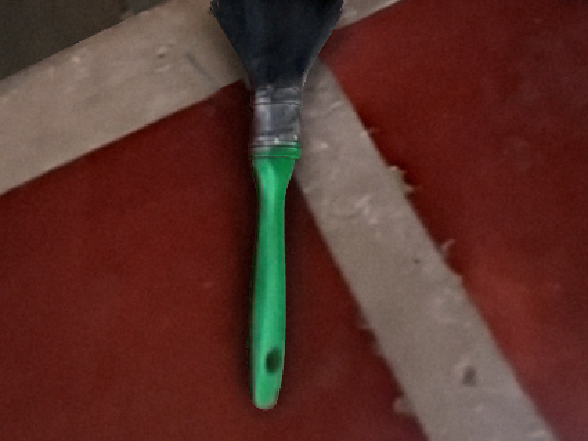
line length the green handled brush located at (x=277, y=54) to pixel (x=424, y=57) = 7.4 cm
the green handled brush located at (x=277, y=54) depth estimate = 15.2 cm
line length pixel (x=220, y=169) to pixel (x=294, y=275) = 6.0 cm
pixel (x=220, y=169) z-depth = 16.8 cm
